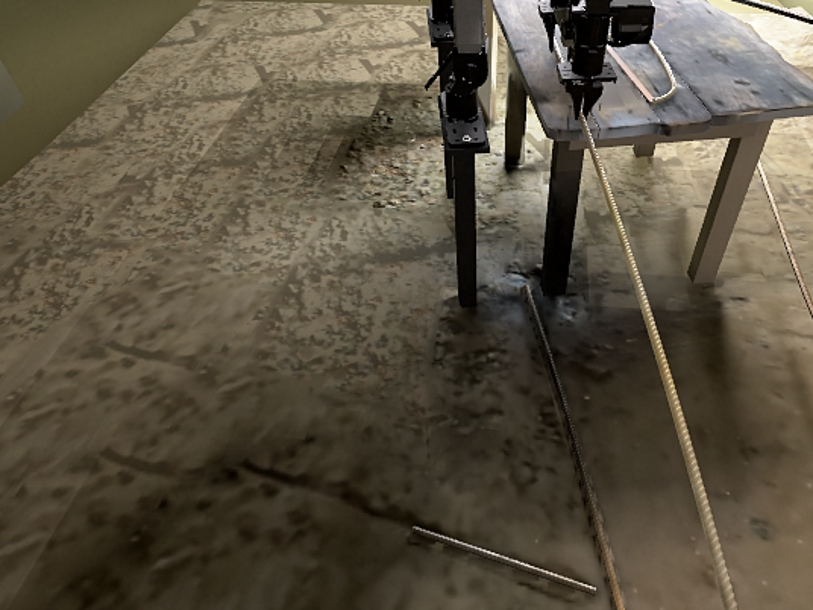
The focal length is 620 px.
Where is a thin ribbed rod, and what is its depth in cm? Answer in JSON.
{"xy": [566, 581], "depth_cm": 107.4}
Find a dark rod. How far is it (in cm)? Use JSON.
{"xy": [583, 474], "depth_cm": 122.0}
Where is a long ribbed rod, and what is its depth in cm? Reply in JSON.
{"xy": [652, 331], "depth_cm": 81.9}
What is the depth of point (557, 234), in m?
1.452
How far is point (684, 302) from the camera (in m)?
1.578
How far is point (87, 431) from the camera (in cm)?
132.8
